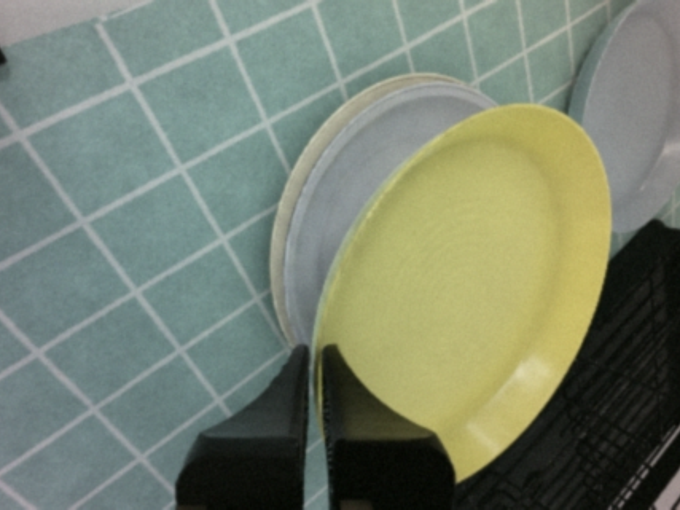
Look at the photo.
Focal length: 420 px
* **the point at <23, 233> to the point at <233, 18> straight line (centimetres):** 13.0
* **Euclidean the point at <83, 397>–the point at <183, 164> (centimetres):** 12.1
* **the point at <233, 18> distance from viewpoint (centimetres):** 18.9
* **the point at <23, 233> camera distance (centimetres):** 16.6
* **the point at <129, 477> observed depth (centimetres):** 21.8
* **the point at <183, 164> camera depth (centimetres):** 19.3
